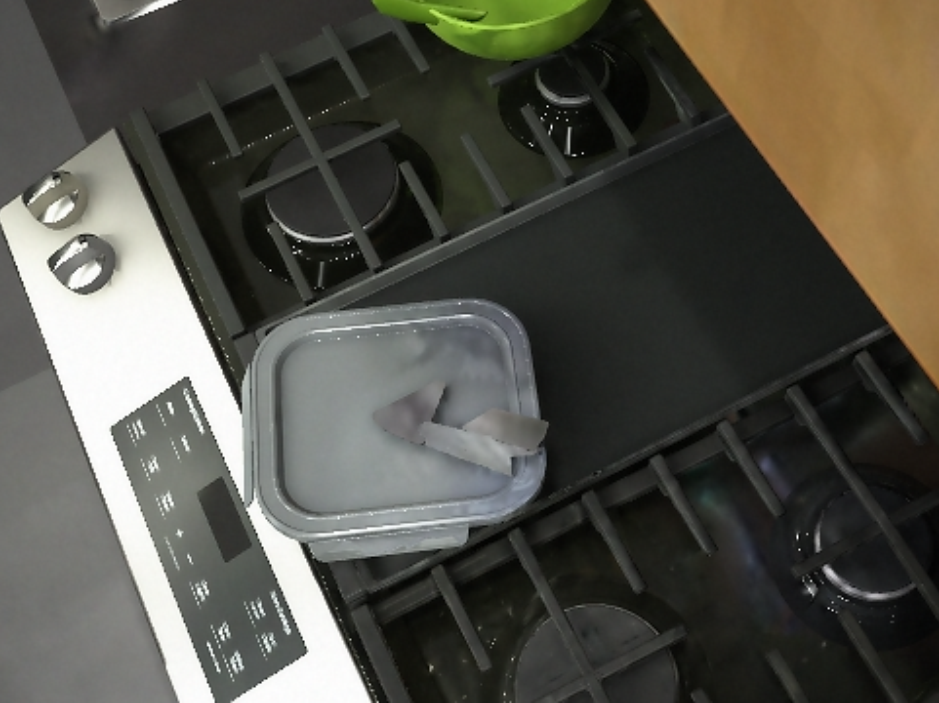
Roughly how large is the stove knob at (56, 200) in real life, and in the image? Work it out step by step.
Actual span ≈ 5.0 cm
Edge pixels: (36, 218), (81, 180)
Apparent span = sqrt((81 - 36)^2 + (218 - 180)^2) = 59 px
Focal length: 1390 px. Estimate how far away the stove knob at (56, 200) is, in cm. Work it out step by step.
Distance = focal length * actual span / apparent span = 1390 * 5.0 / 59 = 117.8 cm
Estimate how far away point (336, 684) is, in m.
0.968
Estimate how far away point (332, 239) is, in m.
1.156
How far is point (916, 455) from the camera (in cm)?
105.8
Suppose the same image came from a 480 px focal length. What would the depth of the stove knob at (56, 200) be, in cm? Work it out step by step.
Distance = focal length * actual span / apparent span = 480 * 5.0 / 59 = 40.7 cm
